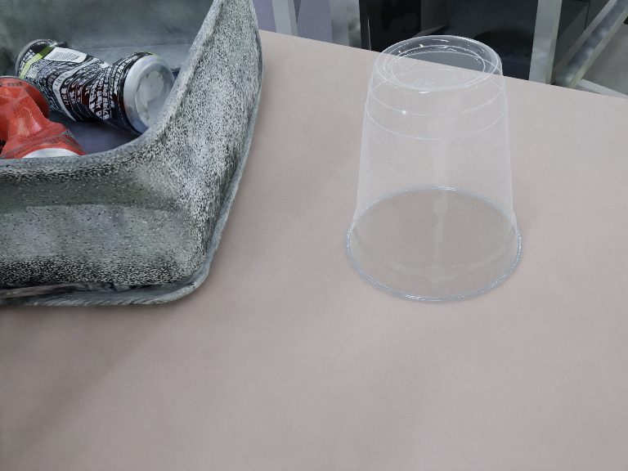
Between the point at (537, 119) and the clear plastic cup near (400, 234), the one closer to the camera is the clear plastic cup near (400, 234).
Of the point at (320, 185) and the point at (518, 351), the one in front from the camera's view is the point at (518, 351).
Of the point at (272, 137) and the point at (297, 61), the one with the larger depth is the point at (297, 61).
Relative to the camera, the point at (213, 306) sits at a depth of 33.8 cm.
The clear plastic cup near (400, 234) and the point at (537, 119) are 18.3 cm apart.
